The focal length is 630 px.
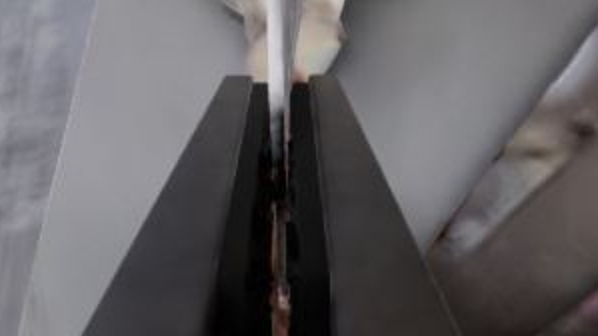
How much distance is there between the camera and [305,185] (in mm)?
56

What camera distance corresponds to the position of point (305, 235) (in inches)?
1.87

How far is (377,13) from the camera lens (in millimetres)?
188

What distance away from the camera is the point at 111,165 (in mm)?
286

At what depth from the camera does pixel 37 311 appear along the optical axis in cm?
36.4

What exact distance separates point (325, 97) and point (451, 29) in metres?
0.108

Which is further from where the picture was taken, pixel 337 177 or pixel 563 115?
pixel 563 115

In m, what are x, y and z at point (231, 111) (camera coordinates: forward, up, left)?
(0.074, 0.007, 0.008)

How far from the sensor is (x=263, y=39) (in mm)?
186

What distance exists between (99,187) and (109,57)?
6.3 cm

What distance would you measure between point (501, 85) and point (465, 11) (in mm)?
22

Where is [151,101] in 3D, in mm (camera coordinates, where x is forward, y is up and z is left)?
(259, 27, 60)

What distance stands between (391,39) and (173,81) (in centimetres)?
9.7

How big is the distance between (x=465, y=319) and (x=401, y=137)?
0.056 metres

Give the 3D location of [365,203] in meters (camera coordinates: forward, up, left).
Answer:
(0.051, -0.003, -0.005)

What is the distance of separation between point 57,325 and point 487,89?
28.3cm

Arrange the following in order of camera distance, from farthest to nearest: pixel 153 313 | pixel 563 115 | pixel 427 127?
pixel 427 127, pixel 563 115, pixel 153 313

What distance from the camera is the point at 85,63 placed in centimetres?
28.1

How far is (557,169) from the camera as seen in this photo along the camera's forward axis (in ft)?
0.516

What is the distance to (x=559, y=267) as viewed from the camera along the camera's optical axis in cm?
16.2

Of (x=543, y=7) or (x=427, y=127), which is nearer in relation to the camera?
(x=543, y=7)

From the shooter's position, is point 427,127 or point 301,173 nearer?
point 301,173

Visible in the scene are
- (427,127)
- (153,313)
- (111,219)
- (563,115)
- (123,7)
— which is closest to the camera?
(153,313)
